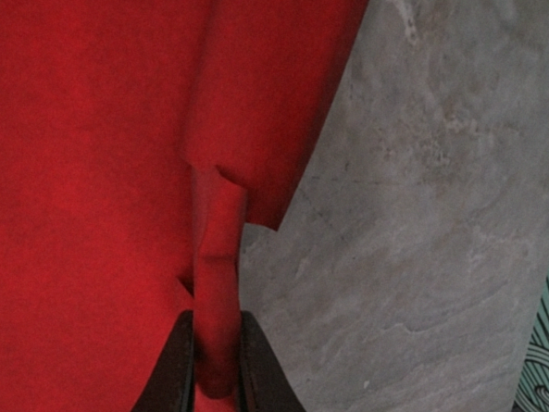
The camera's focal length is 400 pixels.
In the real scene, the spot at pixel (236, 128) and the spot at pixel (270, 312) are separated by 14.4 centimeters, point to point.
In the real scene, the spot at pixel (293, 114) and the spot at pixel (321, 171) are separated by 11.7 centimeters, point to point.
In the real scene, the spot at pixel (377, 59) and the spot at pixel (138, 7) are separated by 12.7 centimeters, point to point.
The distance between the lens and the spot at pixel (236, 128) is 13.1 centimeters.
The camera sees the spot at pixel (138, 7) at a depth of 14.1 centimeters.
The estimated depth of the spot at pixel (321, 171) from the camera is 22.6 centimeters.
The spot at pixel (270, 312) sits 24.2 centimeters from the camera.
